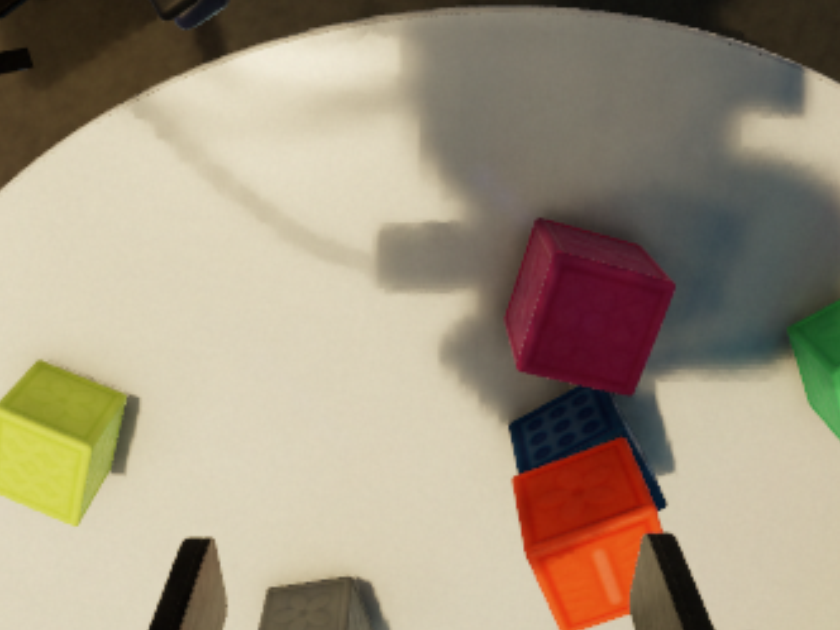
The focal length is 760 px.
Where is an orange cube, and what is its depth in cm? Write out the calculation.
Position in the image: (583, 492)
Edges: (527, 561), (657, 513)
Apparent size = sqrt((657 - 527)**2 + (561 - 513)**2) = 139 px
True size ~ 5.3 cm
Distance = focal length * true size / apparent size = 760 * 5.3 / 139 = 29.0 cm
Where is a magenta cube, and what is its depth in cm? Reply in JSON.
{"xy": [573, 327], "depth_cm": 30.1}
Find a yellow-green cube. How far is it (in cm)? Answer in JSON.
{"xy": [72, 454], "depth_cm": 32.7}
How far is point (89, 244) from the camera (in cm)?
34.2
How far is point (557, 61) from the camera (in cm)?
30.9
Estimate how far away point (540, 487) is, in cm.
31.4
